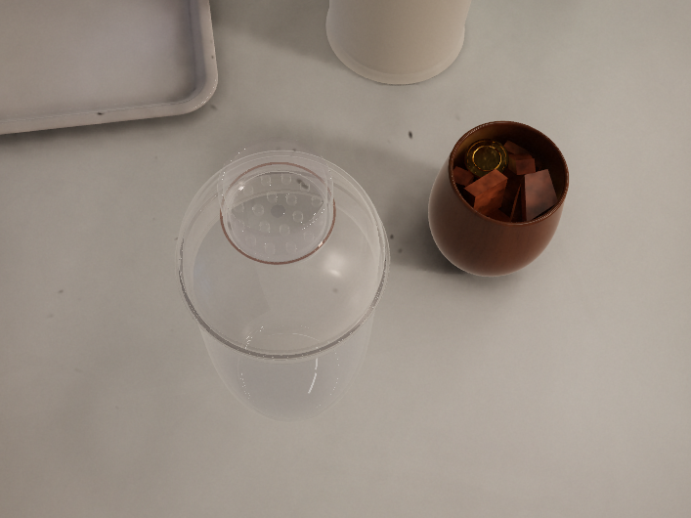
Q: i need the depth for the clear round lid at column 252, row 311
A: 12.1 inches.
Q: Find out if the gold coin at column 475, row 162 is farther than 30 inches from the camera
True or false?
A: False.
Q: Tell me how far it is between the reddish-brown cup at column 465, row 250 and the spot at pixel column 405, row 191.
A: 3.3 inches.
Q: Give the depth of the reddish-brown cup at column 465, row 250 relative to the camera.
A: 18.6 inches.
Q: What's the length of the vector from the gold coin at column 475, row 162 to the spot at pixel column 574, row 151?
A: 4.5 inches.
